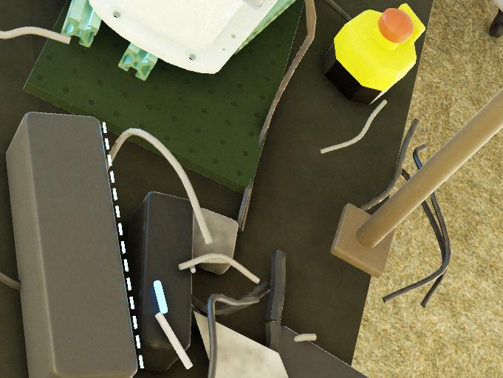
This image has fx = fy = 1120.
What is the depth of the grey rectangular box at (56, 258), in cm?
93.7
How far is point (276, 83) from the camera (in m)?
1.137
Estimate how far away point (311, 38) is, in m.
1.064
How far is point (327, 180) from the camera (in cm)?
111.5
